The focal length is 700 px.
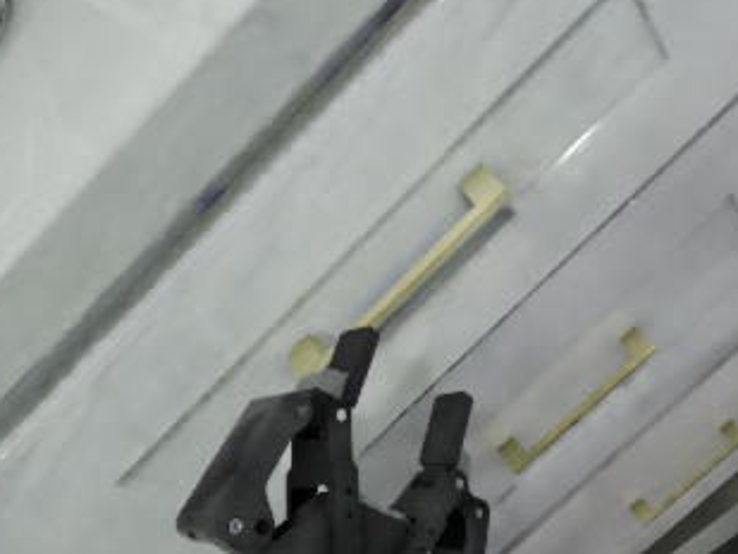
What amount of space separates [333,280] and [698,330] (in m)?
0.342

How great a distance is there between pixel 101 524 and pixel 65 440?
0.242 feet

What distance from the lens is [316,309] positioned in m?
0.386

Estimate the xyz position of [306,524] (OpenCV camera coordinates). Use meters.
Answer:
(-0.020, 0.094, 0.269)

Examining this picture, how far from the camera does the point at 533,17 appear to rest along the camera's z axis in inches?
12.58

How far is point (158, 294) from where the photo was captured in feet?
1.121

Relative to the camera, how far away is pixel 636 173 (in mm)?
406

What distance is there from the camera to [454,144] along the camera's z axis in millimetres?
353

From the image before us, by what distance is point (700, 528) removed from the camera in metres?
0.891

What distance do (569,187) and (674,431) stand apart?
1.217 feet

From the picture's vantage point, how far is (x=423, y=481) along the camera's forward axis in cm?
32.8

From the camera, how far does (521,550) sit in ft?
2.188

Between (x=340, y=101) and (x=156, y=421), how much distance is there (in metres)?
0.193

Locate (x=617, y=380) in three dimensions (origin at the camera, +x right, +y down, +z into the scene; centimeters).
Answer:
(19.3, 8.0, 50.5)

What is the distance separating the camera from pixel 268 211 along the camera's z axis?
1.097 ft

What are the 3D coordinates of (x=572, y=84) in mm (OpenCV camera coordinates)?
(109, -99, 355)
